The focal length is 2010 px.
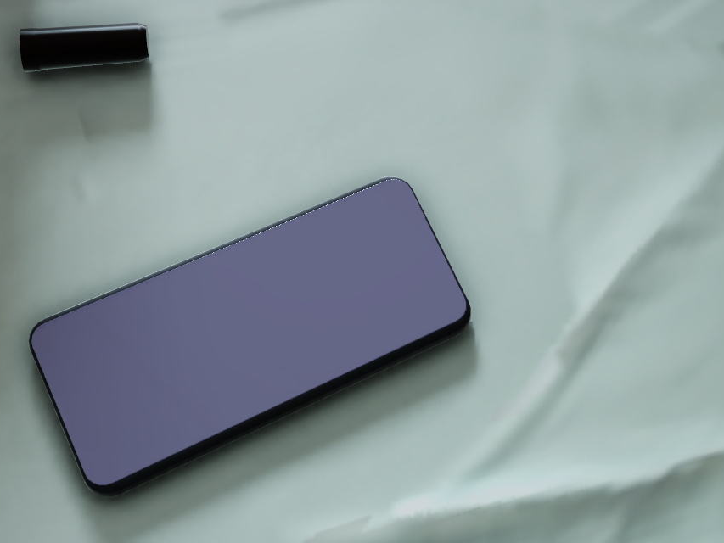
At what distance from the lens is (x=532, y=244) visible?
28.62 inches

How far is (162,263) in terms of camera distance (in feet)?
2.387

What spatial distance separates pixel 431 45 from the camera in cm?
76.5

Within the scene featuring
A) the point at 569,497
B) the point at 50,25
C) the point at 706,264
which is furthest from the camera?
the point at 50,25

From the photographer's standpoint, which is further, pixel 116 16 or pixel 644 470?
pixel 116 16

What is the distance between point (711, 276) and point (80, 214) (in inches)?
9.07

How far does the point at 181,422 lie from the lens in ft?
2.267

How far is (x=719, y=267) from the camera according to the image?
2.365 ft

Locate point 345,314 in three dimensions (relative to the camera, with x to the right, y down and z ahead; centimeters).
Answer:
(-0.6, 1.5, 70.7)

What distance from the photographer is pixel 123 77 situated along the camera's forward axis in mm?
762

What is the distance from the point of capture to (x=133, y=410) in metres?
0.693

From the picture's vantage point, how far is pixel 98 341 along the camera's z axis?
0.705 metres

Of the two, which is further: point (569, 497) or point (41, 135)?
point (41, 135)

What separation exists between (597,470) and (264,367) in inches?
4.74

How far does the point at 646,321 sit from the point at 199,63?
19.6 centimetres

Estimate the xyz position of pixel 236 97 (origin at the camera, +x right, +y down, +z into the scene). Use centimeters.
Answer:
(-4.7, -6.6, 75.7)

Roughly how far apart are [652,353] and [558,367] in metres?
0.034
